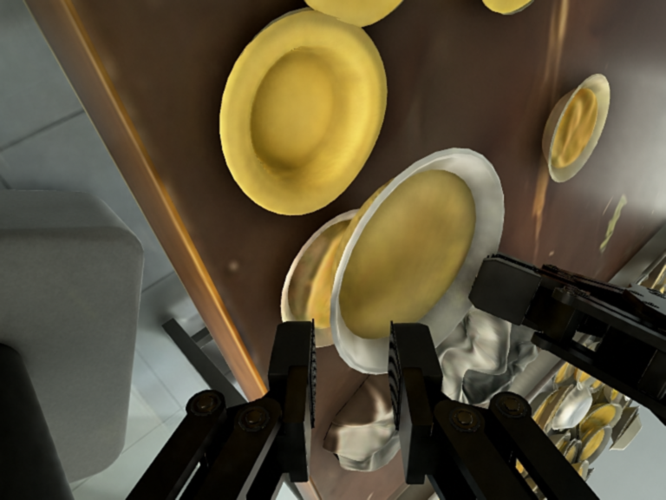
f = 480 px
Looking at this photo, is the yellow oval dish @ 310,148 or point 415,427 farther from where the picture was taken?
yellow oval dish @ 310,148

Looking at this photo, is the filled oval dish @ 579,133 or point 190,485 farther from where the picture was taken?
filled oval dish @ 579,133

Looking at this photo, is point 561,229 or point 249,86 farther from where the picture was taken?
point 561,229

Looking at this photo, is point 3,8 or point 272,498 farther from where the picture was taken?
point 3,8

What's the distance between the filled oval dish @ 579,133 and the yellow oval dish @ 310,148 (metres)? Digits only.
0.231

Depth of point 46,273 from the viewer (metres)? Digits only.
0.706

